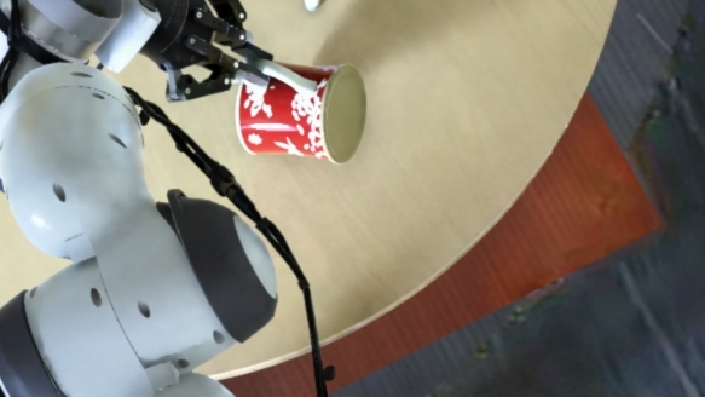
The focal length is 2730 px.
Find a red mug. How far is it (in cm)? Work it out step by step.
Pixel: (321, 108)
Edge pixels: (237, 107), (366, 115)
Size in pixels = √((366 - 237)² + (115 - 107)²) = 129 px
True size ≈ 12.8 cm
Distance = focal length × true size / size in pixels = 2730 × 12.8 / 129 = 270.9 cm
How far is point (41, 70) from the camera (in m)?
2.10
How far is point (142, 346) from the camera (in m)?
1.95
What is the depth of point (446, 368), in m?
3.31
